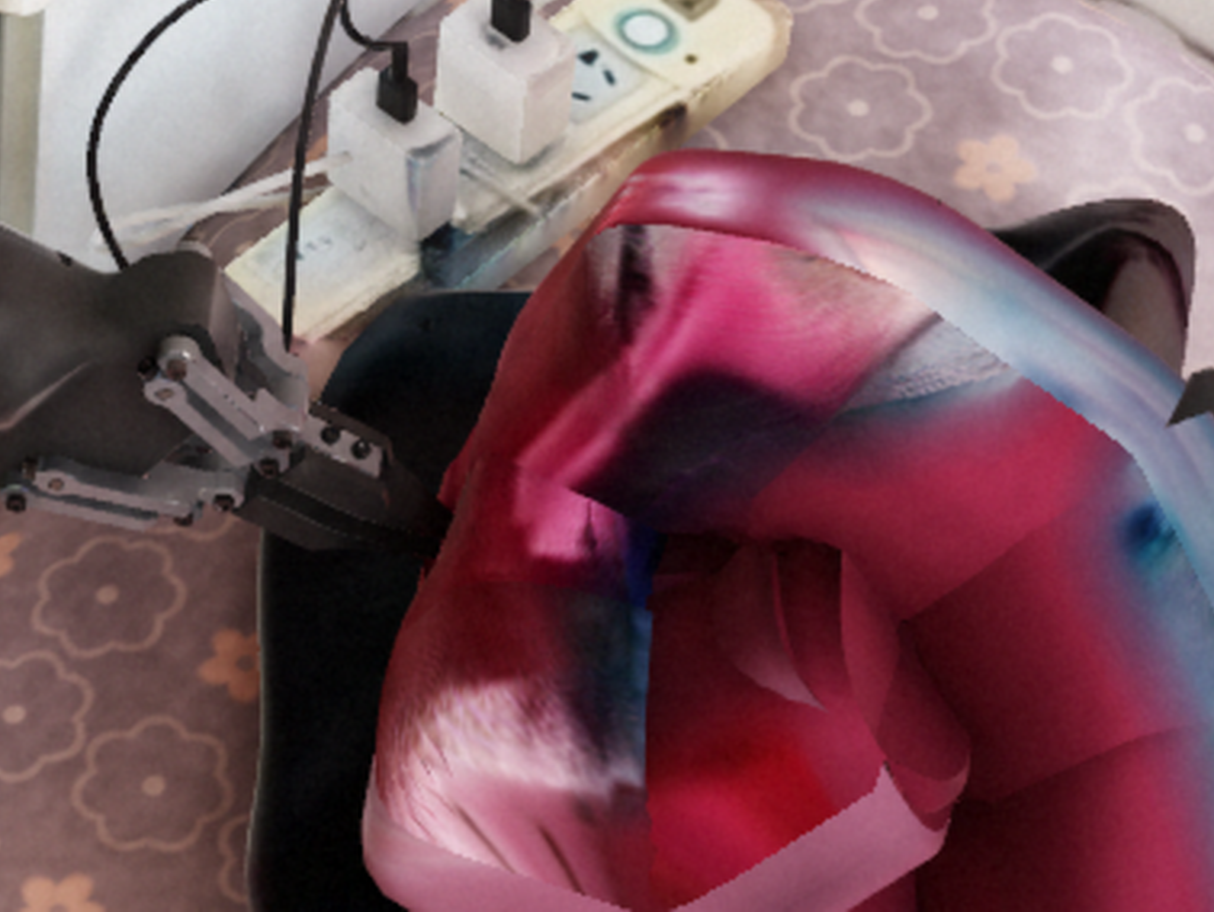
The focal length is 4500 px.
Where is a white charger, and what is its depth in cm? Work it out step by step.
Location: (406, 175)
Edges: (348, 80), (438, 227)
Apparent span = √((438 − 348)² + (227 − 80)²) = 172 px
Actual span ≈ 5.4 cm
Depth = focal length × actual span / apparent span = 4500 × 5.4 / 172 = 141.3 cm
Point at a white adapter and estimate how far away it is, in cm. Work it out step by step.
Location: (492, 69)
Edges: (456, 9), (559, 134)
Apparent span = √((559 − 456)² + (134 − 9)²) = 162 px
Actual span ≈ 5.3 cm
Depth = focal length × actual span / apparent span = 4500 × 5.3 / 162 = 147.2 cm
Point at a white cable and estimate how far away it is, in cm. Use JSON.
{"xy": [232, 197], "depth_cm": 136.0}
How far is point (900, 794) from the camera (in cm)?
110.9
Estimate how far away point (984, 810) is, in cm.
114.8
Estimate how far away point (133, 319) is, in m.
1.142
